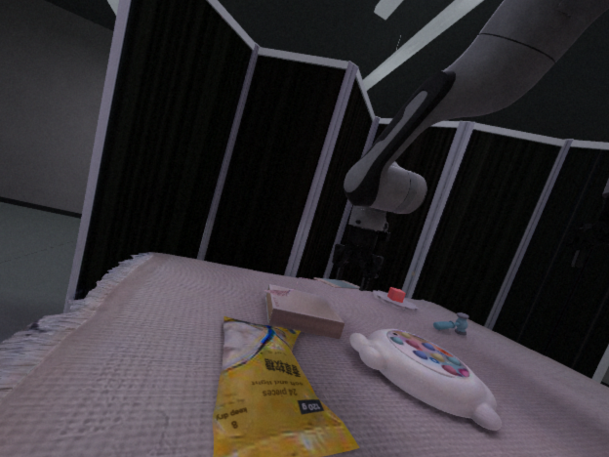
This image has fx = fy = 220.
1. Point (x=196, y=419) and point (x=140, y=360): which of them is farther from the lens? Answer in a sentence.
That would be point (x=140, y=360).
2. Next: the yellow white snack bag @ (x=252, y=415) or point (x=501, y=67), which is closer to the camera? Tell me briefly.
Closer: the yellow white snack bag @ (x=252, y=415)
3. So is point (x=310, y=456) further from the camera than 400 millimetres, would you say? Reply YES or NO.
NO
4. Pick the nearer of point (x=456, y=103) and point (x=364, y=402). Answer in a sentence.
Point (x=364, y=402) is the nearer one.
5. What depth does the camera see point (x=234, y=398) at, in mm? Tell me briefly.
Close to 243 millimetres.
